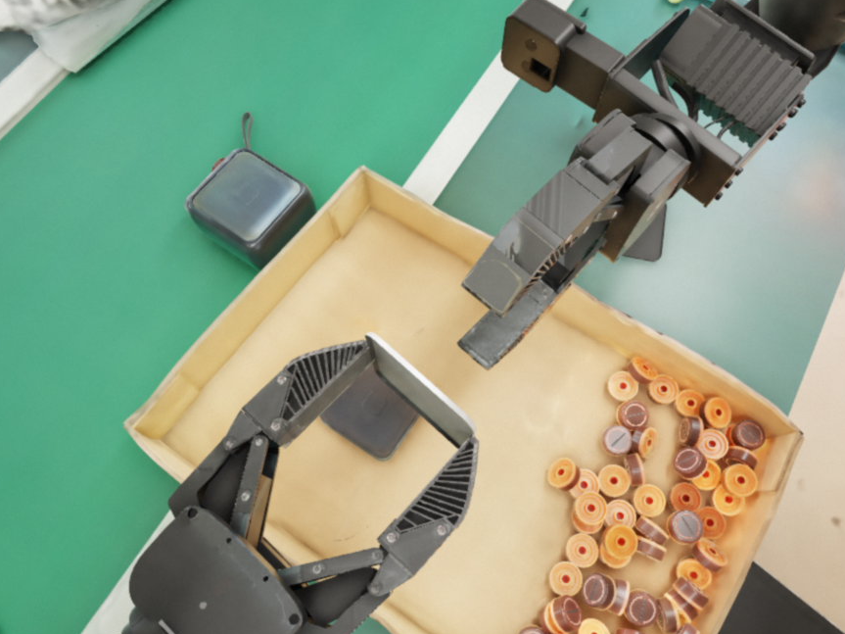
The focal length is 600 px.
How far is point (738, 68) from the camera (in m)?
0.369
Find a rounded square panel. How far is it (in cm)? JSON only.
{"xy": [453, 429], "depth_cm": 33.3}
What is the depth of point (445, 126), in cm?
63.7
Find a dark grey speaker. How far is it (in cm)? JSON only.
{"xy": [235, 203], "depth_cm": 54.5}
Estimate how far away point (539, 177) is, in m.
0.621
